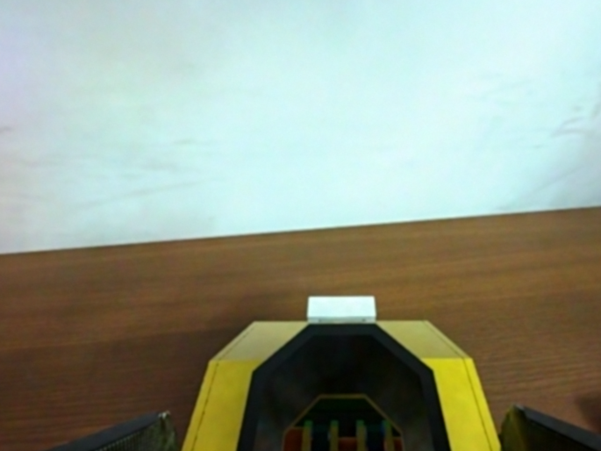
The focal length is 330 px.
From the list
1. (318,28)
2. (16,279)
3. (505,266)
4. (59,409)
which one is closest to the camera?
(318,28)

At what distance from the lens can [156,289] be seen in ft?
1.350

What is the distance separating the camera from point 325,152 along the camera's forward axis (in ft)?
1.267

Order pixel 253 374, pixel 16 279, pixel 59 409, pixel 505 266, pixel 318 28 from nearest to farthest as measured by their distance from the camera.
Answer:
pixel 253 374
pixel 318 28
pixel 59 409
pixel 505 266
pixel 16 279

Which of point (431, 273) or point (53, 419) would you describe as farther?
point (431, 273)

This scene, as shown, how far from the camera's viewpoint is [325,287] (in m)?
0.387

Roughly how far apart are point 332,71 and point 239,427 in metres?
0.313

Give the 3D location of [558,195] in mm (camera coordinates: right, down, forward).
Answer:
(382, -44, 431)

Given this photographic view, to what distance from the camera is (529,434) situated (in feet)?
0.219

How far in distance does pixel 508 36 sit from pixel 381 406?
1.198 ft

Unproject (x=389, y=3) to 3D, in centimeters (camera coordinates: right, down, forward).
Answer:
(8.5, -20.6, 28.4)

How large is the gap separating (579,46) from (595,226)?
0.255 meters

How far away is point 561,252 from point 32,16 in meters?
0.613

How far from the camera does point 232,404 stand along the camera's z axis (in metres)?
0.123

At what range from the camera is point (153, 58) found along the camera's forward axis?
1.057 feet

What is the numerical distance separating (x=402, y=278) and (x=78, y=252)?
42.4 cm

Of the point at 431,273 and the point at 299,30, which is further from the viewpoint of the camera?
the point at 431,273

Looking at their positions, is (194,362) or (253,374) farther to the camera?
(194,362)

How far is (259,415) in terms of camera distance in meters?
0.081

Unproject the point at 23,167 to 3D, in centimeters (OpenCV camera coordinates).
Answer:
(-29.9, -6.6, 40.1)

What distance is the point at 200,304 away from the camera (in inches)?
15.28

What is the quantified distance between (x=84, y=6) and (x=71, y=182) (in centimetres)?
19.6

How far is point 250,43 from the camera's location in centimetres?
31.1
